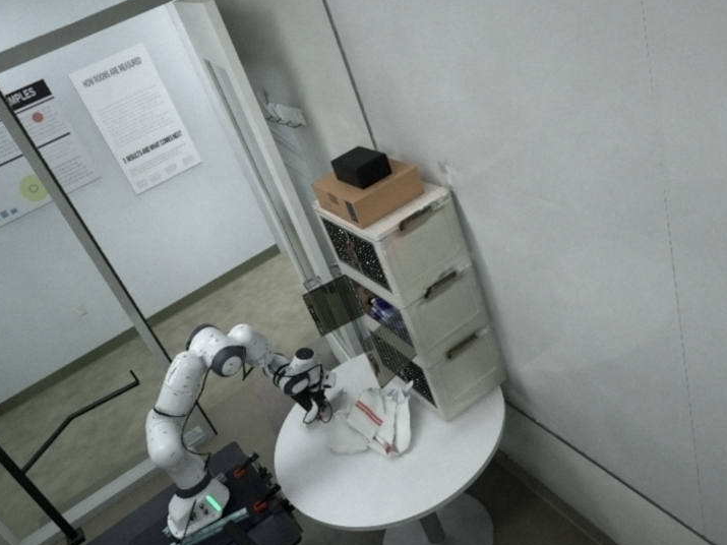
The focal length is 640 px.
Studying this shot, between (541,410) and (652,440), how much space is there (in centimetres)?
54.2

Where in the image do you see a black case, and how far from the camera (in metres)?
[368, 170], 1.989 metres

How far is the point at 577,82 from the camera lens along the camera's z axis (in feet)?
4.415

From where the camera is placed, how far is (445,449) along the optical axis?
2.238 meters

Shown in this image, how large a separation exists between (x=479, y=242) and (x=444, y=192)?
0.200m

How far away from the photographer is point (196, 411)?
3789 millimetres

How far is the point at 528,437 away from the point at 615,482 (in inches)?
18.71

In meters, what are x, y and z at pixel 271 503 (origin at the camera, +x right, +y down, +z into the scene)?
(-0.316, 0.798, 2.214)

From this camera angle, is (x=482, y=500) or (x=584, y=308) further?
(x=482, y=500)

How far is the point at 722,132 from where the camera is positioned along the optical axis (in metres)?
1.121

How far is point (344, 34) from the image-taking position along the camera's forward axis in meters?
2.093

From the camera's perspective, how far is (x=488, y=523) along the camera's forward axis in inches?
109.74

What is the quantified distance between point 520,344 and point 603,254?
0.699 meters

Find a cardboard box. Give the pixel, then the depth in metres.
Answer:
[359, 210], 1.974 metres

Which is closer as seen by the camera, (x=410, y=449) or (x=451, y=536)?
(x=410, y=449)

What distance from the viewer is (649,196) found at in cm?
134.5

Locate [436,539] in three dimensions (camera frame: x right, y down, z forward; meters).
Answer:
(0.314, 1.147, 2.762)

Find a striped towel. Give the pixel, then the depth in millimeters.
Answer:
(394, 428), 2307 millimeters

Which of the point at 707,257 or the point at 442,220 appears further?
the point at 442,220

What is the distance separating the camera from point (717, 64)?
3.482 ft
